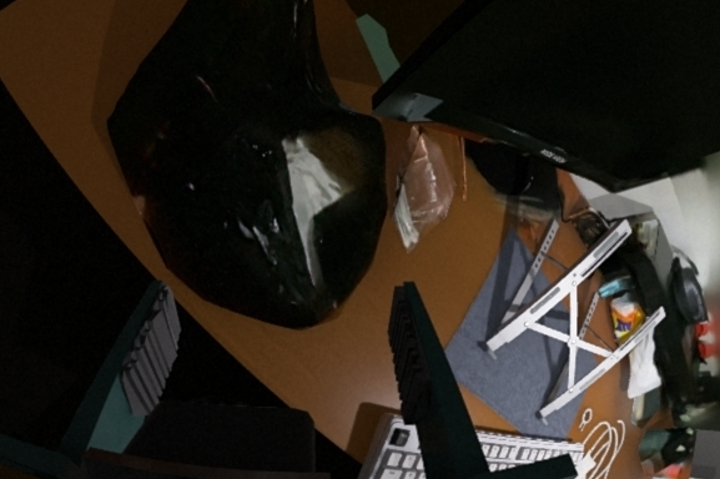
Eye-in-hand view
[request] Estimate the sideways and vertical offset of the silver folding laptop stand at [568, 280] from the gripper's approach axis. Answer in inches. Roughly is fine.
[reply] 13 inches right / 6 inches down
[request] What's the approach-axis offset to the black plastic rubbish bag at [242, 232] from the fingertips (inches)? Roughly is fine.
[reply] 7 inches
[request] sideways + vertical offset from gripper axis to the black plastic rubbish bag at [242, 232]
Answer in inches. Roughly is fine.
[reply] 2 inches left / 3 inches down
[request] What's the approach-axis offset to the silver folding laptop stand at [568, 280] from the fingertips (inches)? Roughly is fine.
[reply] 8 inches
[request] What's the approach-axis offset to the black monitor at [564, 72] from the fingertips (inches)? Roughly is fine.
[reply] 8 inches
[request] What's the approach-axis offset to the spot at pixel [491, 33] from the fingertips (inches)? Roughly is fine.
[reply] 7 inches
